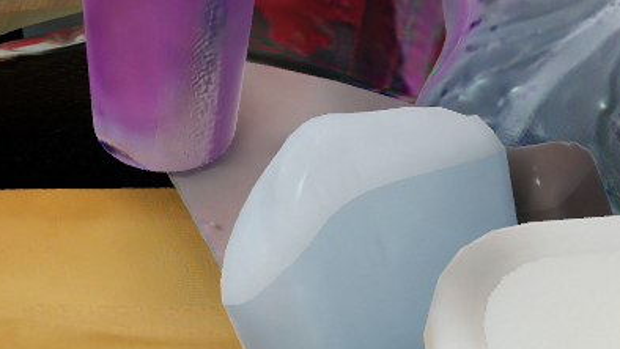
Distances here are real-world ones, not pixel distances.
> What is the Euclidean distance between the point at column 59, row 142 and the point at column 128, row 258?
approx. 14.4cm
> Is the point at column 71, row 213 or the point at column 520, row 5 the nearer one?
the point at column 520, row 5
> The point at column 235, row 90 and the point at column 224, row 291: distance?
approx. 13.5cm
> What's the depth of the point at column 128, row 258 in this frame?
approx. 49.1cm
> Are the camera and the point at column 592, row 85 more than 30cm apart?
yes
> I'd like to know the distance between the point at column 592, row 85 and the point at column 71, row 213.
approx. 24.4cm
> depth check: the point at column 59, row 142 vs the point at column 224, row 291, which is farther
the point at column 59, row 142
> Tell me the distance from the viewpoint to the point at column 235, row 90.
approx. 47.3cm
